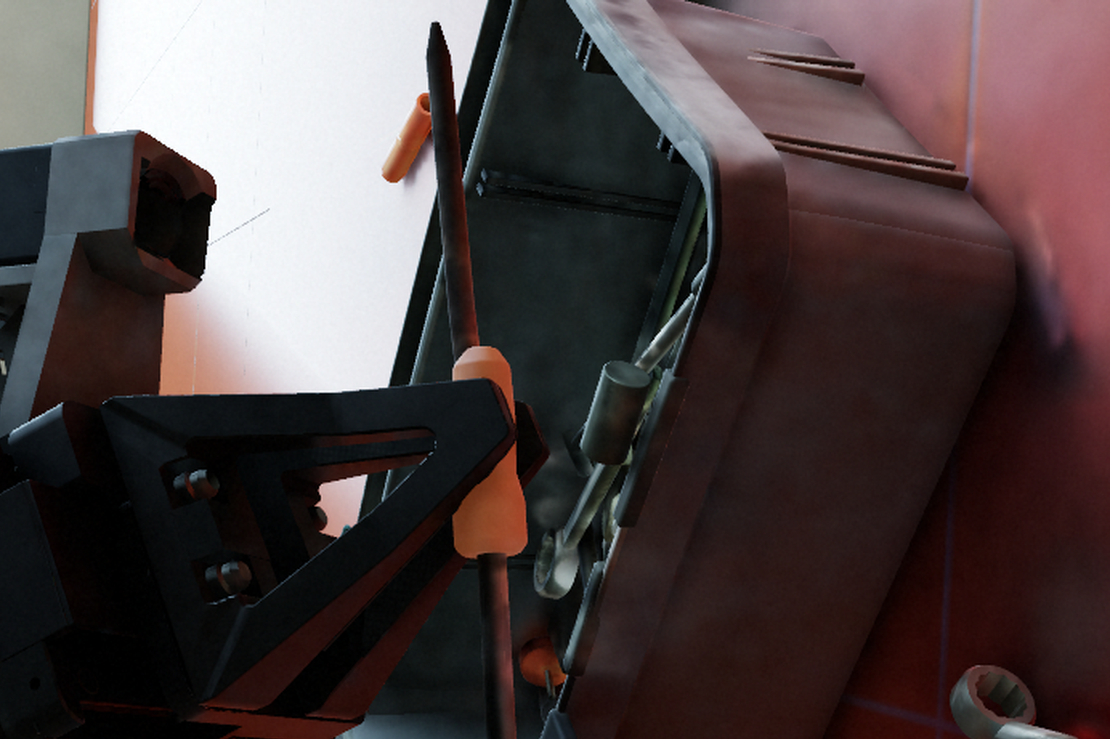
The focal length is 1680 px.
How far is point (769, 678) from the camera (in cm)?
57.0
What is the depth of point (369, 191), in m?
1.24
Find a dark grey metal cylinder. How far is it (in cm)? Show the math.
Pixel: (616, 377)
Edges: (599, 463), (630, 364)
Apparent size = sqrt((630 - 599)^2 + (463 - 364)^2) = 104 px
Physical size ≈ 3.0 cm
Distance from the camera = focal length * physical size / apparent size = 1680 * 3.0 / 104 = 48.5 cm
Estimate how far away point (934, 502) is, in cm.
55.0
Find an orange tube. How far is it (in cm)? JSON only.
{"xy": [406, 140], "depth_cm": 110.3}
